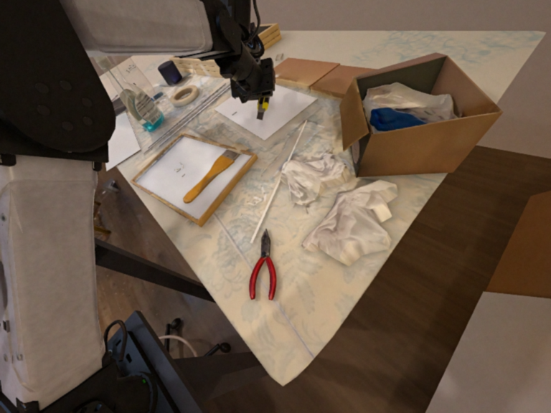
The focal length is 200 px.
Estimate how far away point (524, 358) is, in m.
0.526
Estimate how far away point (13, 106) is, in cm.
12.2
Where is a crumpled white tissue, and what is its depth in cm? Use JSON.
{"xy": [309, 173], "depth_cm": 39.5}
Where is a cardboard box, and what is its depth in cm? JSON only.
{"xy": [417, 149], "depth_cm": 31.9}
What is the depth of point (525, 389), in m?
0.486
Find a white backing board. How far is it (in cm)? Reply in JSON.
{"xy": [200, 158], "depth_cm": 54.9}
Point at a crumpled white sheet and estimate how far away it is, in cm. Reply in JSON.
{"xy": [351, 219], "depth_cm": 31.6}
